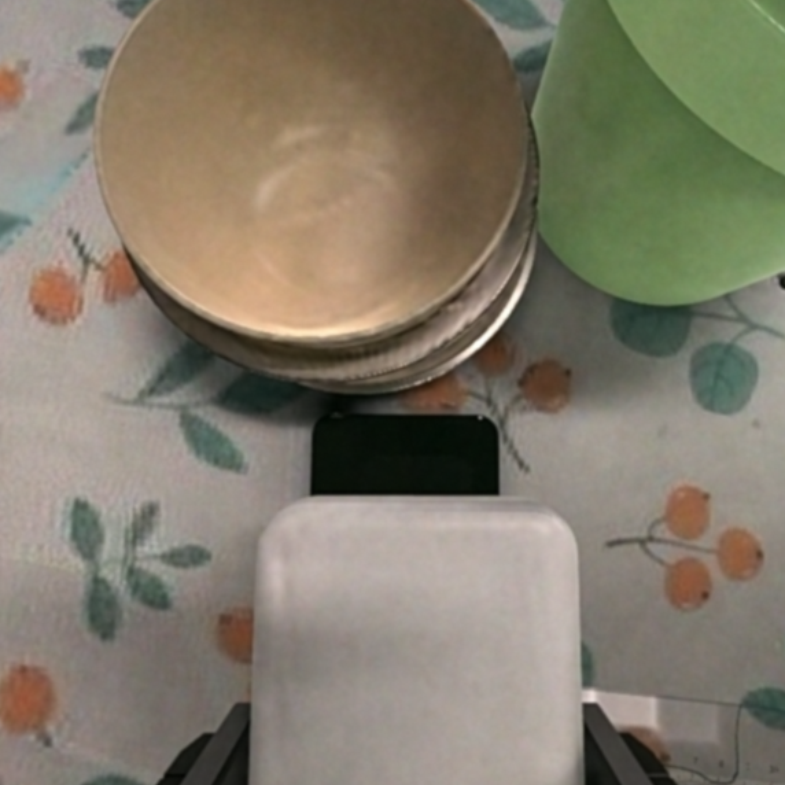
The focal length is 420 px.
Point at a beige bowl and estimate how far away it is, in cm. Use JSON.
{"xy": [321, 135], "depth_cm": 16.3}
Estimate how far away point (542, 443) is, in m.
0.170
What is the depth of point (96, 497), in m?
0.168
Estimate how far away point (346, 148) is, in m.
0.165
